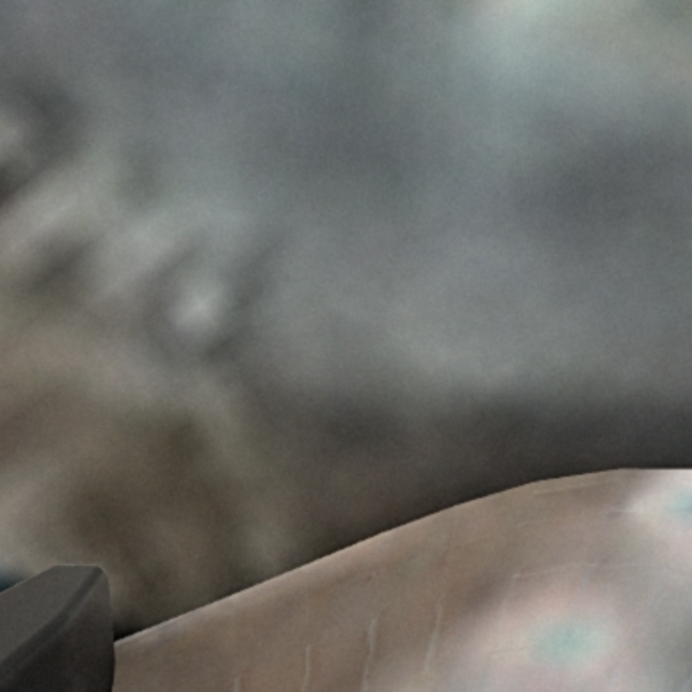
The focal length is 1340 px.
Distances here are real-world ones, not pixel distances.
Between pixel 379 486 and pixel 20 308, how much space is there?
0.039 meters

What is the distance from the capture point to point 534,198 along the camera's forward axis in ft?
0.417

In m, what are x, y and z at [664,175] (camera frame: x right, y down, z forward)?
(0.030, -0.016, 0.127)

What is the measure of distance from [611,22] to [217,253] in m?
0.043

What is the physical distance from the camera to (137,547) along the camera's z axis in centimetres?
13.0

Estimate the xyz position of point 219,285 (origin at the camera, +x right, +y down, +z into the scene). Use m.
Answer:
(-0.012, -0.006, 0.130)

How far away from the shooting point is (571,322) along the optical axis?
12.6 cm

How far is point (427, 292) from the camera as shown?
0.417 feet

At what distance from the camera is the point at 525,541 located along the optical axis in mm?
113

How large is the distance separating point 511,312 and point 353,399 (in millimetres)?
17

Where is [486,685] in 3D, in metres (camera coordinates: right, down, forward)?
(0.011, 0.027, 0.106)

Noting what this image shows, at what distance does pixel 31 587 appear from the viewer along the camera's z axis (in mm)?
99

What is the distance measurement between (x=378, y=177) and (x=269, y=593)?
4.0 centimetres

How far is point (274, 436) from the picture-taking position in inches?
5.04

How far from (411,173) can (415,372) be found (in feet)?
0.061

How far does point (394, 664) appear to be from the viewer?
0.357ft

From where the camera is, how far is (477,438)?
0.126 meters

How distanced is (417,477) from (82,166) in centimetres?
4.4
